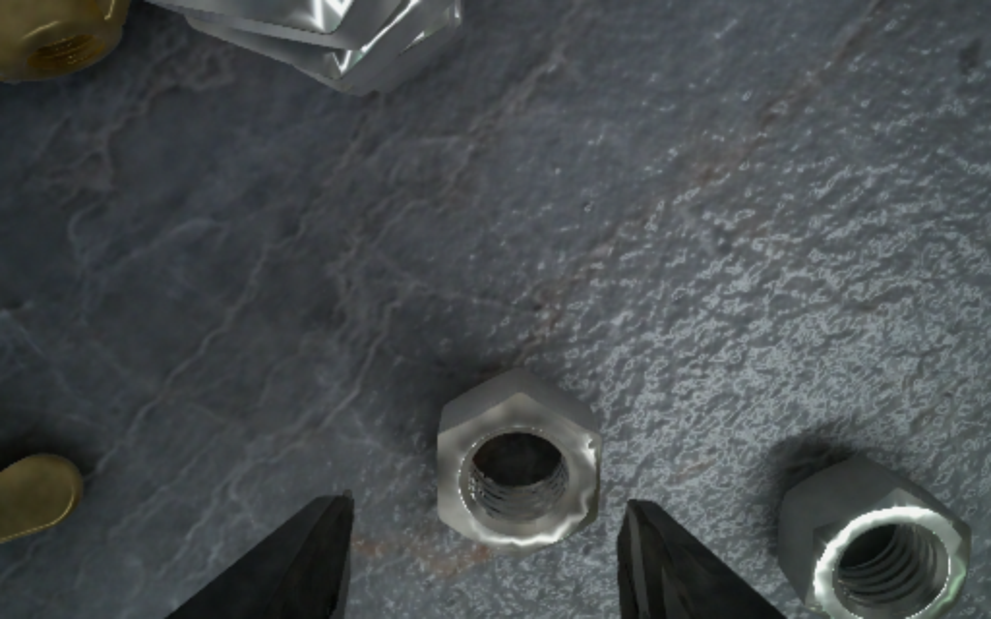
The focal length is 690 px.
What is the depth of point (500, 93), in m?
0.10
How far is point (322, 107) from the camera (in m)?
0.10
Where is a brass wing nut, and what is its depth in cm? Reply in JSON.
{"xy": [53, 500], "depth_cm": 10.8}
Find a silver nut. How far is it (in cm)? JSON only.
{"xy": [477, 422], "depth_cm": 9.6}
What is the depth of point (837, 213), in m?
0.10
